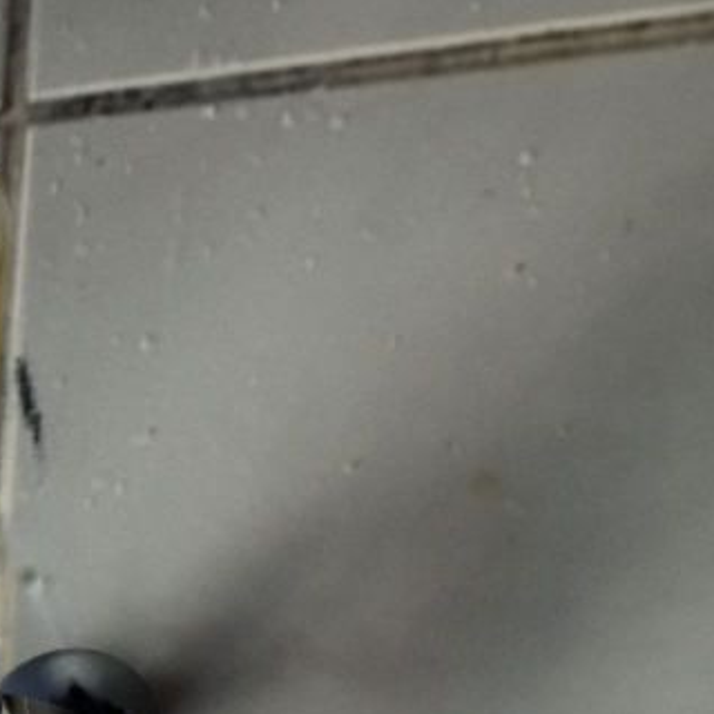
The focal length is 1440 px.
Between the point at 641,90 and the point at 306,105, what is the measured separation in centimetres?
8.3

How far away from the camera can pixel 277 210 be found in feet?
1.179

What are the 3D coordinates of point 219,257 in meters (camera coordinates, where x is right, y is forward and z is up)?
(-0.034, 0.358, 0.025)

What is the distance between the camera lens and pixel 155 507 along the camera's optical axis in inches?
13.35

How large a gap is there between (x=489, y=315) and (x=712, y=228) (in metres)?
0.055

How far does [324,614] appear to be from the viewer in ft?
1.061

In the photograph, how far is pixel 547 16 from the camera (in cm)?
36.3

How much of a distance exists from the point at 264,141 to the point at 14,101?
0.073 m

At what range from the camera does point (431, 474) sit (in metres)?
0.330

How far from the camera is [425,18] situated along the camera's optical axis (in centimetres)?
37.0

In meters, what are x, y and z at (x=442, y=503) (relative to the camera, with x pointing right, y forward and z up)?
(0.019, 0.327, -0.033)

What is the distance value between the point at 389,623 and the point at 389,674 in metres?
0.011

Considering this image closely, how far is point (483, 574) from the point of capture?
0.320 metres

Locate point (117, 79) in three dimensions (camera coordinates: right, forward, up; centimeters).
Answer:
(-6.4, 38.1, 7.4)

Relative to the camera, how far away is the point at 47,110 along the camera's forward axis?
1.253ft

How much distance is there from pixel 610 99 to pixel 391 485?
0.109 metres

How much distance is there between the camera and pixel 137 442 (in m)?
0.345

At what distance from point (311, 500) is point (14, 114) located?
0.137 meters
